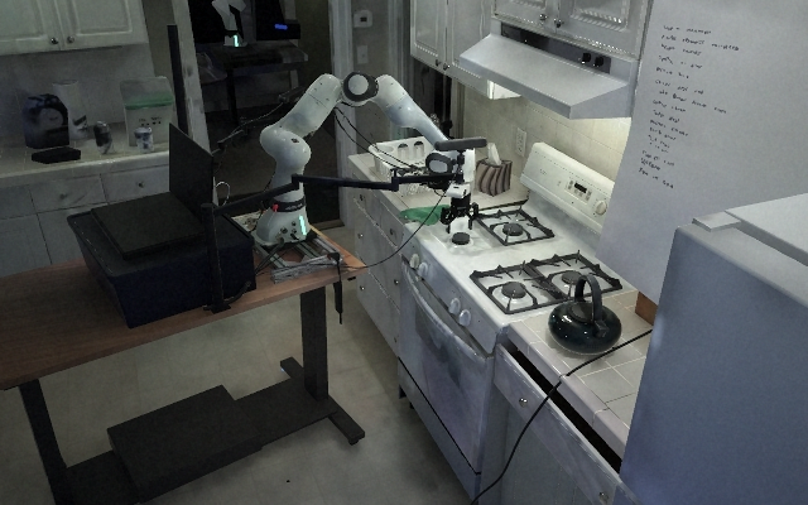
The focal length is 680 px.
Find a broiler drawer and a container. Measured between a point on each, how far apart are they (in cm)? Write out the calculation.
Broiler drawer: at (437, 433), depth ≈ 263.8 cm
Container: at (154, 100), depth ≈ 330.7 cm
Difference in the image plane ≈ 197.9 cm
Depth difference = 330.7 − 263.8 = 66.9 cm
Total distance = √(difference in the image plane² + depth difference²) = √(197.9² + 66.9²) = 208.9 cm
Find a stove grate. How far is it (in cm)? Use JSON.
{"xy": [548, 279], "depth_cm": 228.1}
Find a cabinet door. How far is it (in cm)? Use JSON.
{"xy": [424, 38], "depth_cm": 297.4}
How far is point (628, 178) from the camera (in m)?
1.85
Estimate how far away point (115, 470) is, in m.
2.58
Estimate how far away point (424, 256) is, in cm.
249.7
